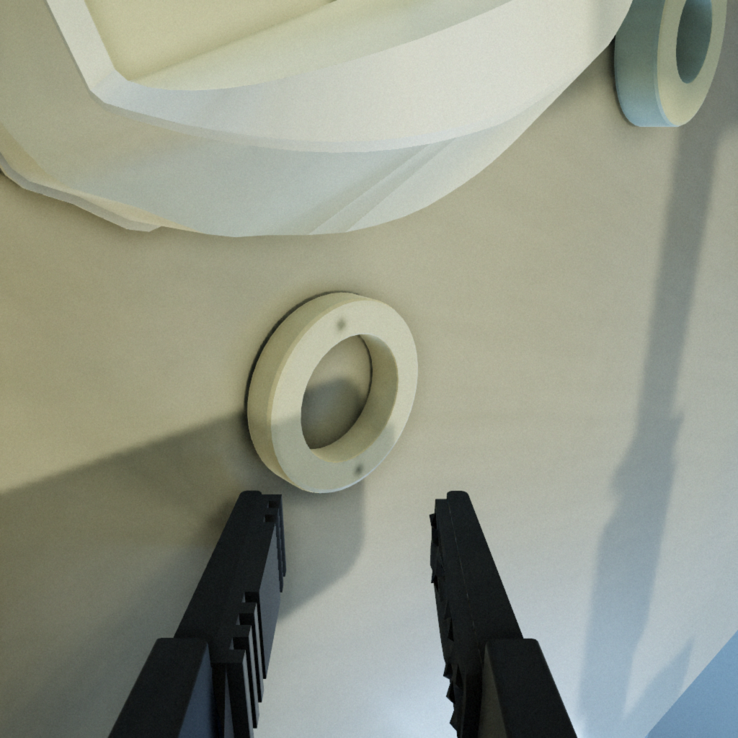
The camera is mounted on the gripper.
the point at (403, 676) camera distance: 17 cm
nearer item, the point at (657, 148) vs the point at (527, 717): the point at (527, 717)
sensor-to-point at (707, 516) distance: 40 cm
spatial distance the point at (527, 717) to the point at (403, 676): 12 cm
